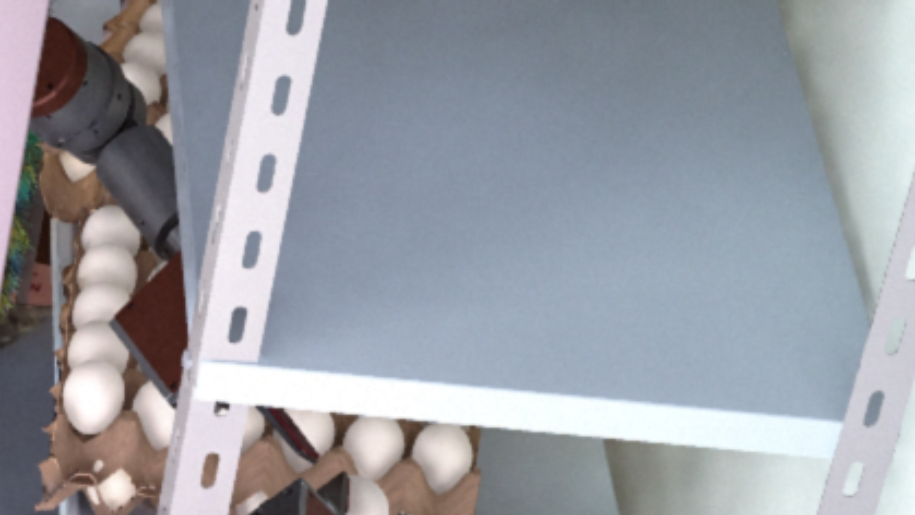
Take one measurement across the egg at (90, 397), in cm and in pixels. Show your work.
Real size ≈ 4.1 cm
Opposite edges: (63, 397), (123, 397)
Apparent size = 123 - 63 = 60 px
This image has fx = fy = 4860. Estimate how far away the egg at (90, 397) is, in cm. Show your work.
Distance from the camera = focal length * real size / apparent size = 4860 * 4.1 / 60 = 332.1 cm
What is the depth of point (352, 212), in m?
2.873
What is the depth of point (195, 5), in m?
3.038
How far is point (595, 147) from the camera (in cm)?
298.0
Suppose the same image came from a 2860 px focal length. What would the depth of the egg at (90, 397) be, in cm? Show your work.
Distance from the camera = focal length * real size / apparent size = 2860 * 4.1 / 60 = 195.4 cm
